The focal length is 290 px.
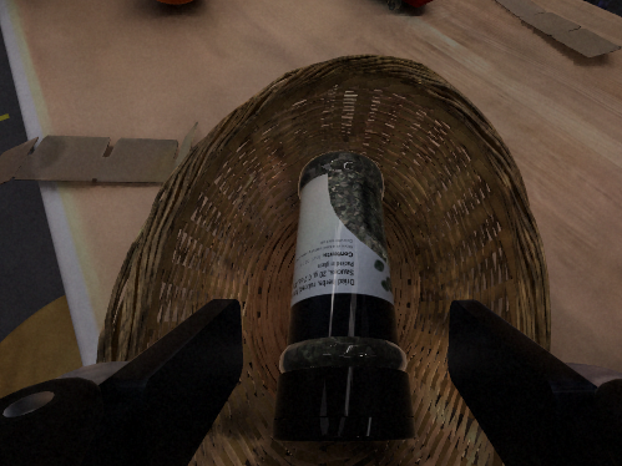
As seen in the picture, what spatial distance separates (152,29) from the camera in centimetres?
32.7

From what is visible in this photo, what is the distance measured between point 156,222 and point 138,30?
1.043 ft

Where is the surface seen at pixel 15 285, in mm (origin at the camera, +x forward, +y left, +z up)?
(1354, 1188, -219)

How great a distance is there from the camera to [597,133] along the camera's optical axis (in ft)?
0.686

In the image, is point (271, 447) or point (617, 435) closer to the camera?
point (617, 435)

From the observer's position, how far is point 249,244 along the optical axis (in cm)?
16.7

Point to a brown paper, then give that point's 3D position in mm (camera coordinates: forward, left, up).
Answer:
(534,13), at (304, -264, 256)

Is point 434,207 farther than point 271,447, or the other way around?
point 434,207

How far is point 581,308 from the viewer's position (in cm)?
14.6

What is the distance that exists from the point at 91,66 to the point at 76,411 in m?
0.360

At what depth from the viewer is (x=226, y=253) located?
0.152 m

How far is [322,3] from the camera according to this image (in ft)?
1.119

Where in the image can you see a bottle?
[353, 332]

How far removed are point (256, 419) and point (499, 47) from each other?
38.0cm

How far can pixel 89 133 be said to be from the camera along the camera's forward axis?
0.817ft

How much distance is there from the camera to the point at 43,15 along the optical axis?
1.156 ft

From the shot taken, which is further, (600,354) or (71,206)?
(71,206)

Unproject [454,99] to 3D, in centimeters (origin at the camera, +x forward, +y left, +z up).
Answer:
(13.9, -7.5, 6.8)

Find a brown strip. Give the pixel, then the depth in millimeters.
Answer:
(67, 150), 230 millimeters

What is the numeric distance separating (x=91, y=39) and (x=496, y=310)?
43.0cm
